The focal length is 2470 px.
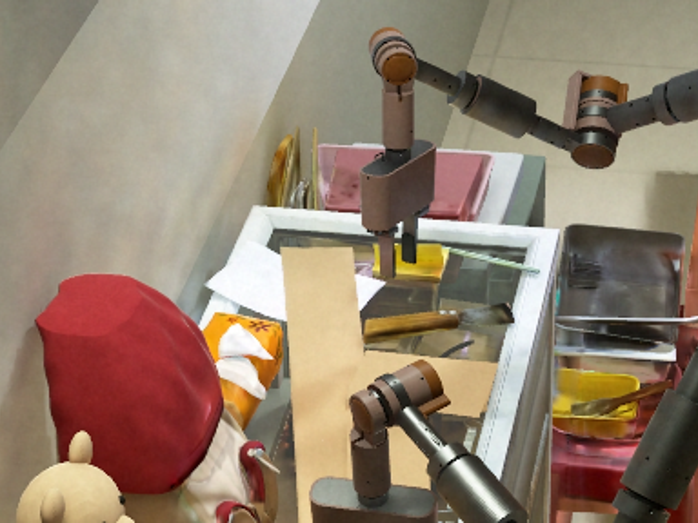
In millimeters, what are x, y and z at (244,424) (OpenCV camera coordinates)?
(-138, 215, 3262)

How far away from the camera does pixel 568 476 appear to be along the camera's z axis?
13.305 ft

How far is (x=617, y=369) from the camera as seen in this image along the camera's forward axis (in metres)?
4.234

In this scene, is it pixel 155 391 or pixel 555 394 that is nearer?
pixel 155 391

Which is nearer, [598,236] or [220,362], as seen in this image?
[220,362]

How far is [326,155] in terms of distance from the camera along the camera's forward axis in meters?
4.437

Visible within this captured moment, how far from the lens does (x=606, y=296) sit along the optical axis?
14.710 ft

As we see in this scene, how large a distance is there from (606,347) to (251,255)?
798 mm

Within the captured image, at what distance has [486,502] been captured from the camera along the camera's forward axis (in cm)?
263.8

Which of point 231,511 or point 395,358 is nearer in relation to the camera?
point 231,511

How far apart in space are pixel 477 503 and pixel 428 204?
874 mm

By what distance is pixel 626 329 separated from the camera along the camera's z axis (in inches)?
172.70

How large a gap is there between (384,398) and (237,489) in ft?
1.096

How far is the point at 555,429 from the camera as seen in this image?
405.5cm

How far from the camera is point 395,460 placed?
10.637 ft

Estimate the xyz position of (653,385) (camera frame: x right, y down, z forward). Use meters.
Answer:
(0.507, 0.207, 4.122)

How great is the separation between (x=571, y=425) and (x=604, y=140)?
0.786m
